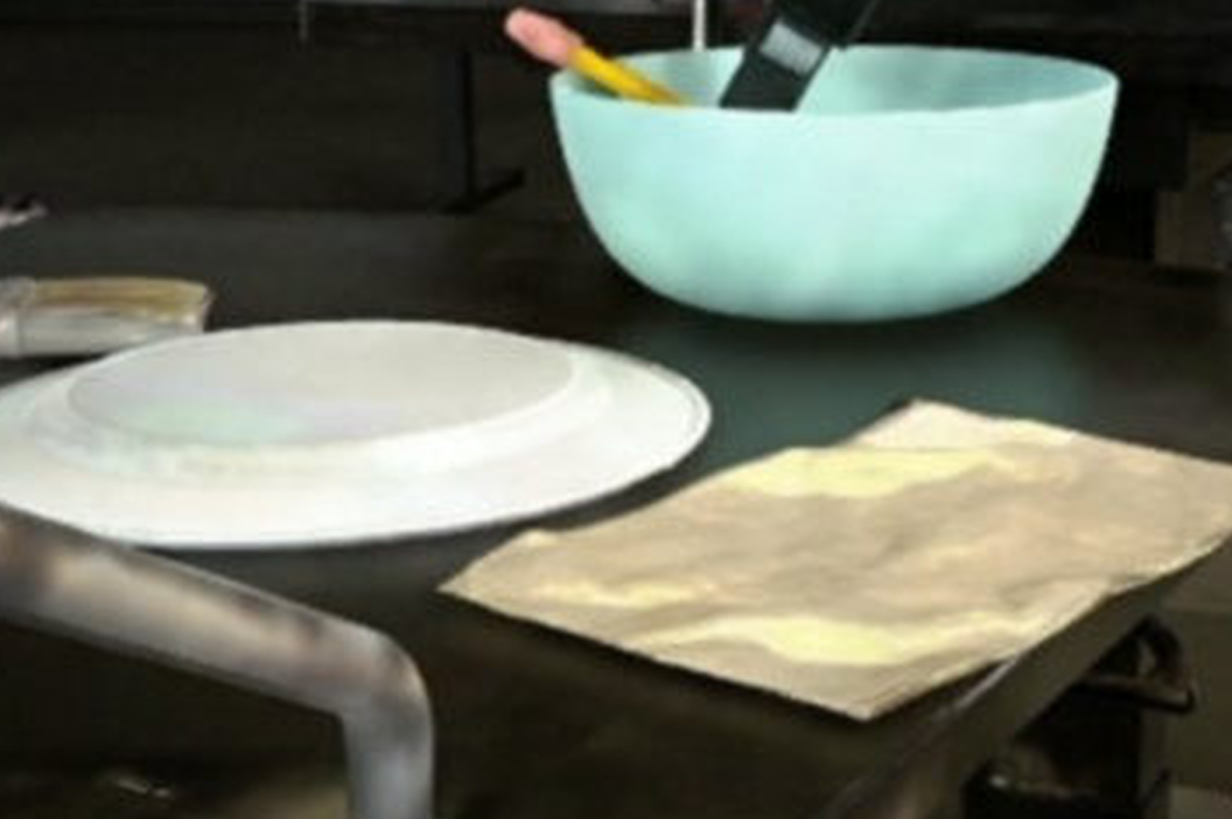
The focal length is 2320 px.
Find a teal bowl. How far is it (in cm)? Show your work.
Location: (1002, 180)
Endpoints: (574, 183), (1091, 183)
Size in pixels = 1091 − 574 = 517 px
Actual size ≈ 15.0 cm
Distance from the camera = focal length × actual size ÷ size in pixels = 2320 × 15.0 ÷ 517 = 67.3 cm
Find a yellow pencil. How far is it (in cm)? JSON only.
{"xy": [593, 64], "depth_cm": 72.0}
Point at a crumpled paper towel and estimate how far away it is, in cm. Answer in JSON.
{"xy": [796, 610], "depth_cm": 43.0}
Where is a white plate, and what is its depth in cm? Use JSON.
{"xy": [274, 428], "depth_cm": 52.8}
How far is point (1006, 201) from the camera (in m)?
0.647
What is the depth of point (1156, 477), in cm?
51.6
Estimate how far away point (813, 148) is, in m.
0.624
